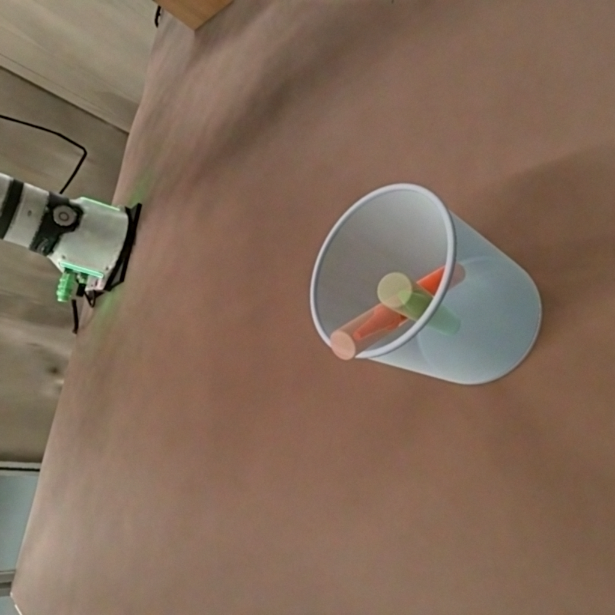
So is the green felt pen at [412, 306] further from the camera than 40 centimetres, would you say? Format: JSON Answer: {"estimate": false}
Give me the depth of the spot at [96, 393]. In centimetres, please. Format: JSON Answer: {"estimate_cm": 78.8}
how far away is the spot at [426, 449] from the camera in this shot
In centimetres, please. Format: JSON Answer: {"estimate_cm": 27.9}
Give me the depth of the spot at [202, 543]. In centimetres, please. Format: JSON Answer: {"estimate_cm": 42.9}
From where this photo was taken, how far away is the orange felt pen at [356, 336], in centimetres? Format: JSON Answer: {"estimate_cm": 19.5}
